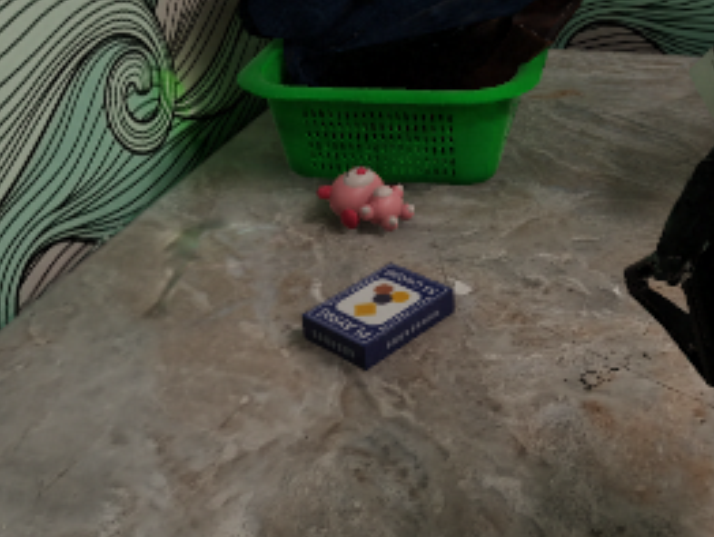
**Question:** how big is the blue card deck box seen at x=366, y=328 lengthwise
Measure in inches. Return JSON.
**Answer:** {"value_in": 3.8}

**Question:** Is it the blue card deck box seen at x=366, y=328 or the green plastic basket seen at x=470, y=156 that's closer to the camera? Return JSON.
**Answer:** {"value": "blue card deck box"}

